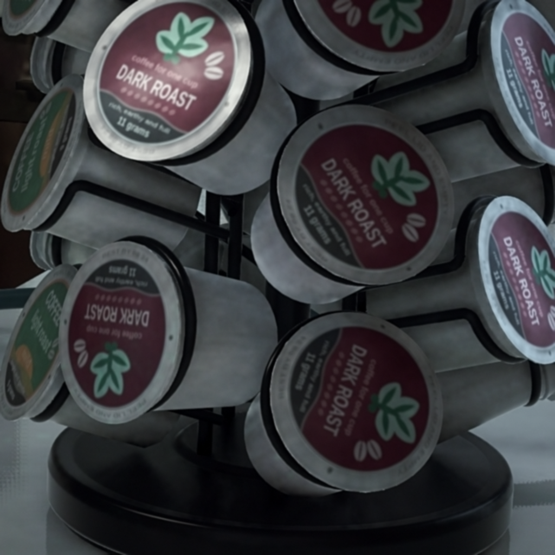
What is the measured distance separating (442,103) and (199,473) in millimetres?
134

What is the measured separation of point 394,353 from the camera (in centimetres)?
52.9

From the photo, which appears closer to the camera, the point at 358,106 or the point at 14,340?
the point at 358,106

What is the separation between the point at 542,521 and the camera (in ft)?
1.98

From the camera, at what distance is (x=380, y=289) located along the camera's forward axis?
22.21 inches

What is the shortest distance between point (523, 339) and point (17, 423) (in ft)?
0.72

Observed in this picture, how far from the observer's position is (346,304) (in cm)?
56.8

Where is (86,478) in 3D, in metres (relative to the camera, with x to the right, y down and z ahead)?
(-0.057, 0.060, 0.570)

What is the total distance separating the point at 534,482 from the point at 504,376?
64mm

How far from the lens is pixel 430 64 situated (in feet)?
1.78

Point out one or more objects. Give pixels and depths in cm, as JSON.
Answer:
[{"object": "coffee pod", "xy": [365, 162], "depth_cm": 51.1}]

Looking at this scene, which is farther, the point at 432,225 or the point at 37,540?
the point at 37,540

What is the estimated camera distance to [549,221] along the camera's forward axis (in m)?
0.59

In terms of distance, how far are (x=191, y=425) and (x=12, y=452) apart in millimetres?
73

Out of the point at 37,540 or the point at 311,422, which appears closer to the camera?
the point at 311,422

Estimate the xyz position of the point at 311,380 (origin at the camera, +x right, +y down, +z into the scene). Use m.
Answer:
(0.009, 0.028, 0.518)

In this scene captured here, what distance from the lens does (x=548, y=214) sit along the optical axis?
23.20 inches

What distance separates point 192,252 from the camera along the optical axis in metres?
0.60
